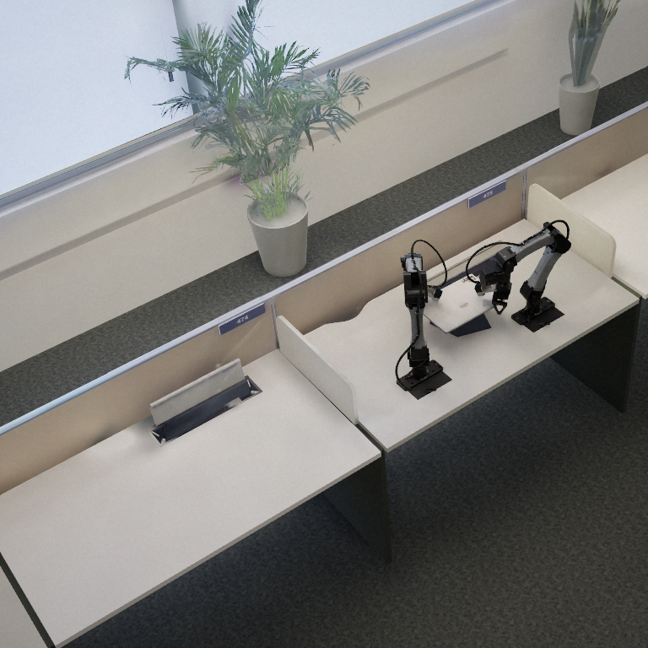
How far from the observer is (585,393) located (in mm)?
5478

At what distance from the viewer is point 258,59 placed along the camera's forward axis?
18.336 ft

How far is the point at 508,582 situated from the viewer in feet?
15.485

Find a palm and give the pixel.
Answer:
(283, 240)

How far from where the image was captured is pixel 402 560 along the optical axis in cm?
484.6

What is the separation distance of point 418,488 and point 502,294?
41.11 inches

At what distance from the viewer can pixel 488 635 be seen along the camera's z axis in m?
4.542

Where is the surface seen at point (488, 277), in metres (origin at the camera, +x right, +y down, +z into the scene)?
(0.669, -0.191, 4.570)

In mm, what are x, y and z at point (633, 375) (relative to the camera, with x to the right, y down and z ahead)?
(1528, 256, 5539)

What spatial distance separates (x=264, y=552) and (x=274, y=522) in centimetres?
16.4

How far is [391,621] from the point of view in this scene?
15.185 ft

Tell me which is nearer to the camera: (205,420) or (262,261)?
(205,420)

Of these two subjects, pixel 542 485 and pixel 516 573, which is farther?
pixel 542 485

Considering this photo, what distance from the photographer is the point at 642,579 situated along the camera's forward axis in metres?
4.678

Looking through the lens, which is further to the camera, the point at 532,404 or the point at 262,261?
the point at 262,261

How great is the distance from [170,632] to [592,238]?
2488 millimetres

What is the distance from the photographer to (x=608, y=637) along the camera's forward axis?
14.736 feet

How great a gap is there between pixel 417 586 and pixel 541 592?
20.30 inches
